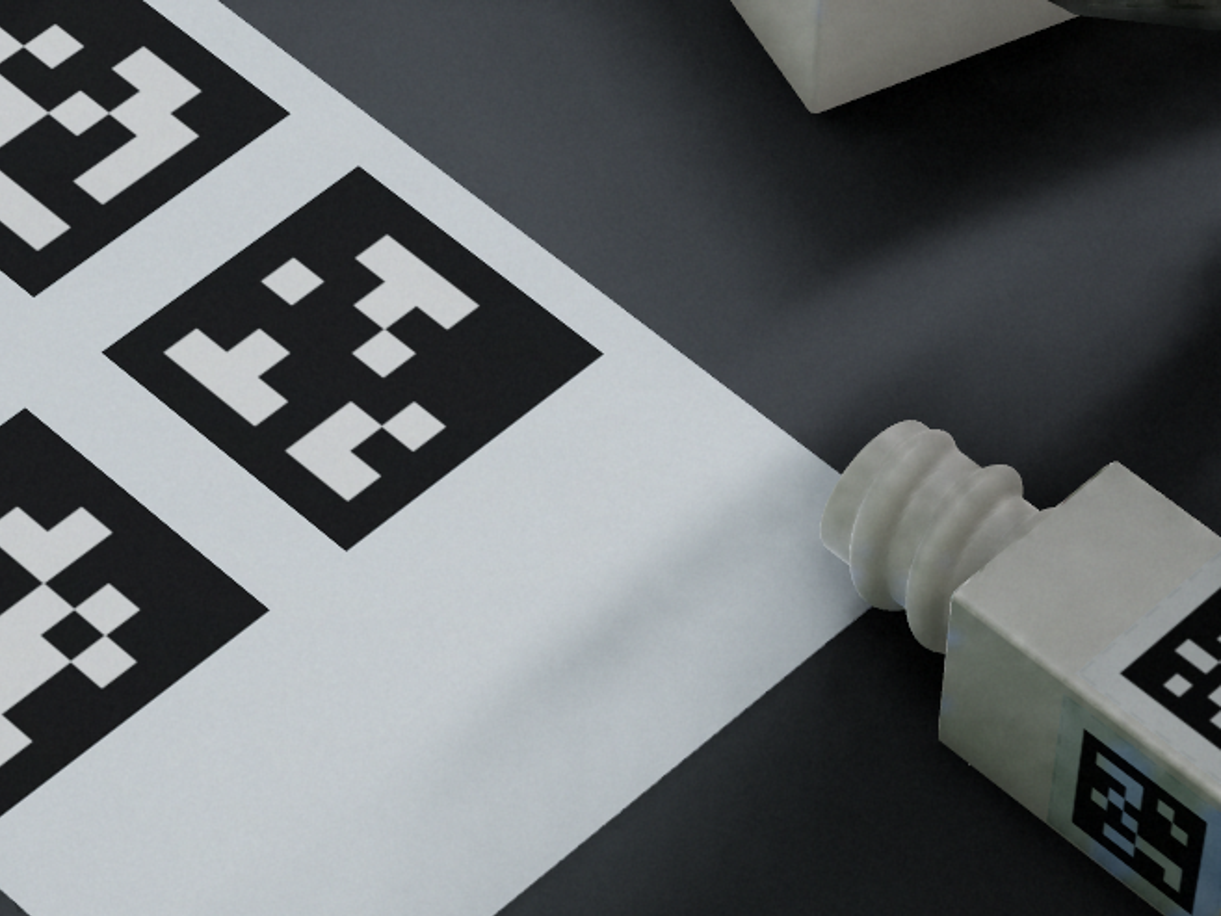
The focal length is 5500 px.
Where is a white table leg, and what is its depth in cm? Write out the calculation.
Location: (1114, 760)
Opposite edges: (985, 774), (1188, 514)
Apparent size = sqrt((1188 - 985)**2 + (774 - 514)**2) = 330 px
True size ~ 4.1 cm
Depth = focal length * true size / apparent size = 5500 * 4.1 / 330 = 68.3 cm
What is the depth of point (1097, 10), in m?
0.65
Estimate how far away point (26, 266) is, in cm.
73.1
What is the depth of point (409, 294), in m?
0.73
